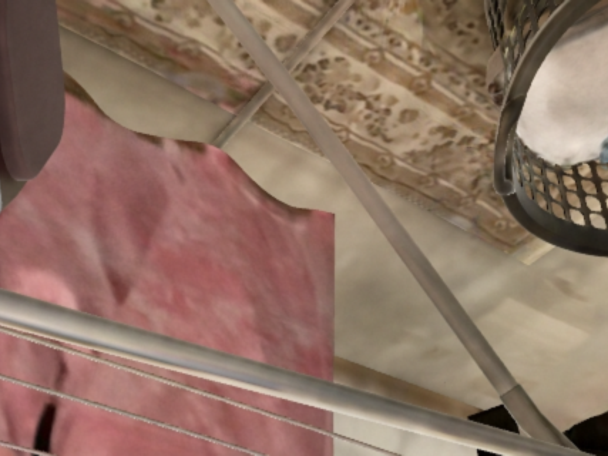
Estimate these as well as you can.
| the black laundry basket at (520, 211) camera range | 101.3 centimetres |
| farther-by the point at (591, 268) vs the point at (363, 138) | 30.5 centimetres |
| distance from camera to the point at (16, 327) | 34.6 centimetres |
